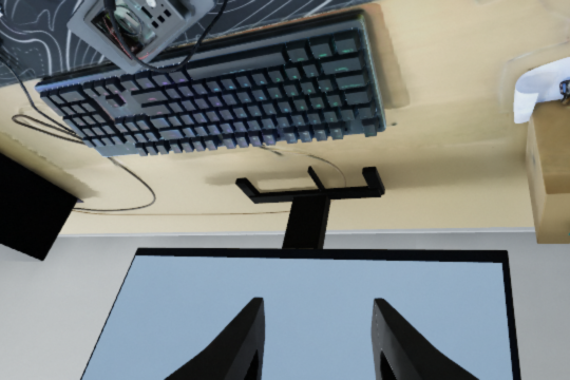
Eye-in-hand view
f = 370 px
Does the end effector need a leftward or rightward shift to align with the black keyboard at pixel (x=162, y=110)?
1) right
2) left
2
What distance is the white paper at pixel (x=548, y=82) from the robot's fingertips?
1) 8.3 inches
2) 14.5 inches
2
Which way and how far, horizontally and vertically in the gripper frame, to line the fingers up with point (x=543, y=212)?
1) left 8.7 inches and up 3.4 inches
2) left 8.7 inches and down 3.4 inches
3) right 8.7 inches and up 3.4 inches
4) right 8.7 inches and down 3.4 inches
4
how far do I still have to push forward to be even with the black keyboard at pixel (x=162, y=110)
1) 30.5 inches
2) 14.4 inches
2
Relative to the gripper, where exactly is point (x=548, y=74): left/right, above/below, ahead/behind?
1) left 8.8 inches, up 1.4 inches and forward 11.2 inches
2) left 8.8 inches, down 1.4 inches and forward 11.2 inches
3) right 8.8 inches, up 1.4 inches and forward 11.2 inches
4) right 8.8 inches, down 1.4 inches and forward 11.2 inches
3
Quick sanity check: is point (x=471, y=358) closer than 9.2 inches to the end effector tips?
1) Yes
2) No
2
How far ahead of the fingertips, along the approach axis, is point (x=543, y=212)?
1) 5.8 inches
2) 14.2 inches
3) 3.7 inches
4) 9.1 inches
4
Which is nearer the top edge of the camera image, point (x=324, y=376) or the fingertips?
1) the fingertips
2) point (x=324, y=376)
1
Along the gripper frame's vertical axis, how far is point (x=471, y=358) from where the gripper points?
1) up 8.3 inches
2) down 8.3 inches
2
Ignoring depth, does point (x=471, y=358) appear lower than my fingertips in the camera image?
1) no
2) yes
2
